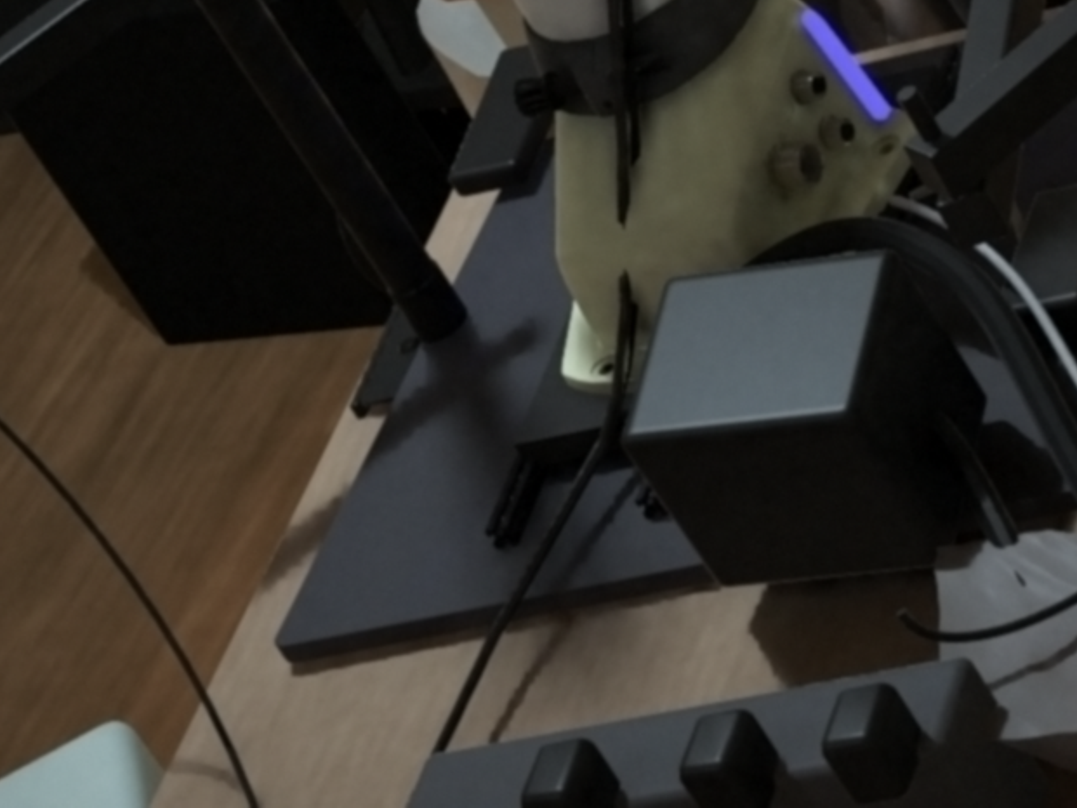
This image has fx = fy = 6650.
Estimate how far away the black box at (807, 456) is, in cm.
303.2
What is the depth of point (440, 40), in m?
4.417
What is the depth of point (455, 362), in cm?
333.1
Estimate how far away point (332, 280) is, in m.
4.999
